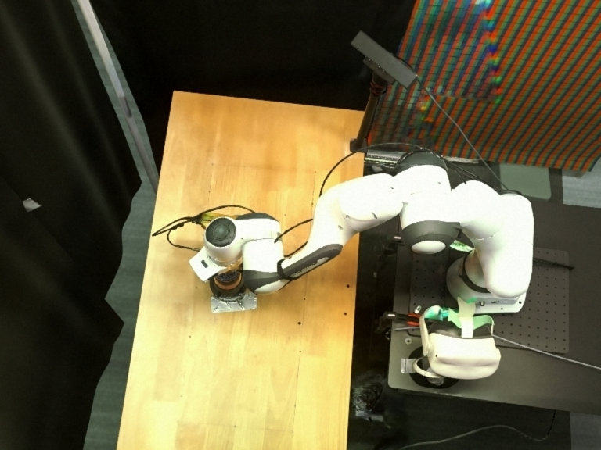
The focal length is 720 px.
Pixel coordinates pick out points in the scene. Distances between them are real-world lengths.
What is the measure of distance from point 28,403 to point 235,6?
1.212 m

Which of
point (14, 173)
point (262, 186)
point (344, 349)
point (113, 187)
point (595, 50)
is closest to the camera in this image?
point (14, 173)

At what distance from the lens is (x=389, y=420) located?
9.092 feet

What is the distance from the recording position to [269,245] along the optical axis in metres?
1.622

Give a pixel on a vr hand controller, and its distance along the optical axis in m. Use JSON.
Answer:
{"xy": [434, 379], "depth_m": 1.895}

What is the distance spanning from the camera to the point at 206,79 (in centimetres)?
219.9

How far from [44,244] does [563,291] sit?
142.1 centimetres

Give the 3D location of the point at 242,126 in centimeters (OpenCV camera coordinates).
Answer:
(-17.6, -29.9, 218.8)

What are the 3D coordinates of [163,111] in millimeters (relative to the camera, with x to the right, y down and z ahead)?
(-432, -361, 2295)

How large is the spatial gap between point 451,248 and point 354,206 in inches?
28.28

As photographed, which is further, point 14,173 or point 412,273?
point 412,273

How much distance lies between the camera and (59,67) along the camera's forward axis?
190.9 cm

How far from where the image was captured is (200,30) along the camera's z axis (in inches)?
78.77

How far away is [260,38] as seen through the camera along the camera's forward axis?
205.7 centimetres

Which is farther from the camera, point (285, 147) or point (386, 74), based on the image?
point (285, 147)

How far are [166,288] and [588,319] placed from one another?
47.32 inches

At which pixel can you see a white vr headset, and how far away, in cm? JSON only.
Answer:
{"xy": [444, 357], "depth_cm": 178.7}

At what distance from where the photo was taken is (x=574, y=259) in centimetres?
212.9

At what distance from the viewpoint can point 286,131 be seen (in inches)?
86.28
